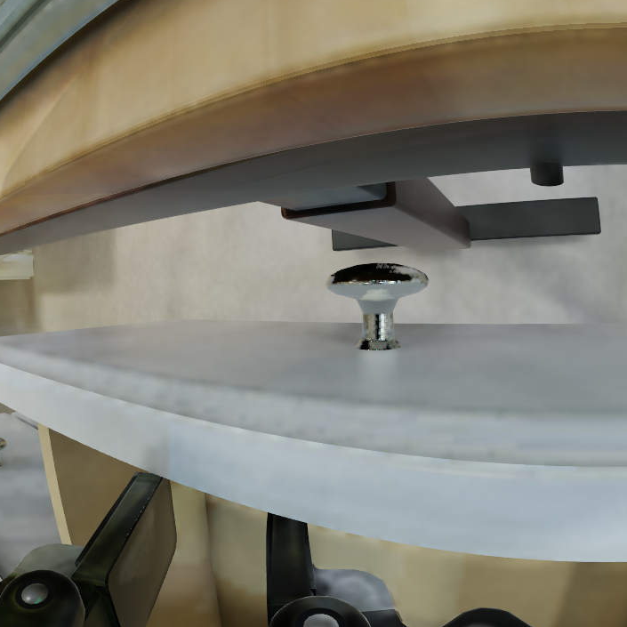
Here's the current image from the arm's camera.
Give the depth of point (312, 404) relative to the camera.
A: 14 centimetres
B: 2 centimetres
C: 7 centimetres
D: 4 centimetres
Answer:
C
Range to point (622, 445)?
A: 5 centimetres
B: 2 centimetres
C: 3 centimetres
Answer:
A
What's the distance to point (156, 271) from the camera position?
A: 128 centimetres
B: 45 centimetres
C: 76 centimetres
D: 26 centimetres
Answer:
A
